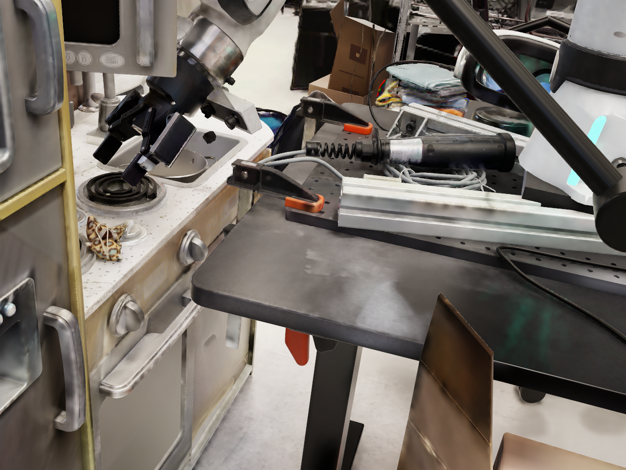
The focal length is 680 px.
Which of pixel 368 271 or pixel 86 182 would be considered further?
pixel 86 182

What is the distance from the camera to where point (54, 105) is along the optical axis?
1.943 feet

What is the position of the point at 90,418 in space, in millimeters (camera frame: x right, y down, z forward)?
(-275, 227, 841)

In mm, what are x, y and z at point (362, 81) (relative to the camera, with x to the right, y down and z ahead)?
(178, -556, 2459)

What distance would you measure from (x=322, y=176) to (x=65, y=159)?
288mm

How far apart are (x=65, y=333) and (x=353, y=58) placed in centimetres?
187.6

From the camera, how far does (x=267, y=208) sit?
744 millimetres

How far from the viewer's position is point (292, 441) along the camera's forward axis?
1.397 meters

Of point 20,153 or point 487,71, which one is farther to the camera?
point 20,153

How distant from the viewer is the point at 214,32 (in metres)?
0.828

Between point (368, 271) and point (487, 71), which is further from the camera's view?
point (368, 271)

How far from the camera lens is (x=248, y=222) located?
2.335 feet

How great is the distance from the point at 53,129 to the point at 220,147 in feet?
2.184

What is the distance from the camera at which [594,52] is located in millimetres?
662

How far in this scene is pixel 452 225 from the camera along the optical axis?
693 mm

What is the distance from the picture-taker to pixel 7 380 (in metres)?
0.701

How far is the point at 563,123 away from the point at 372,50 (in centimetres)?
200.4

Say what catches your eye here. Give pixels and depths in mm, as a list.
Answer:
- leopard print plush toy (108,242): 862 mm
